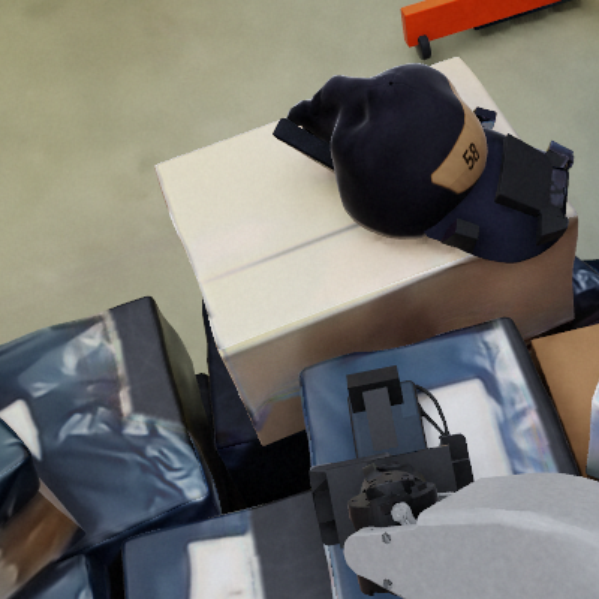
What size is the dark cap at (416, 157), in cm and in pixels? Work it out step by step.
True size ≈ 29.3 cm
Edges: (313, 96), (556, 242)
Size in pixels = √((556 − 313)² + (242 − 96)²) = 283 px
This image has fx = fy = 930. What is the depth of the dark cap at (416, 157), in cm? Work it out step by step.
Distance = focal length × true size / size in pixels = 930 × 29.3 / 283 = 96.3 cm
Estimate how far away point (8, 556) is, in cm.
96.2
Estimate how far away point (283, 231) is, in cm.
101.1
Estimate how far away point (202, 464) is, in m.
1.08
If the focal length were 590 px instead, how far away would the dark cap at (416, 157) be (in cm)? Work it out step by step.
Distance = focal length × true size / size in pixels = 590 × 29.3 / 283 = 61.1 cm
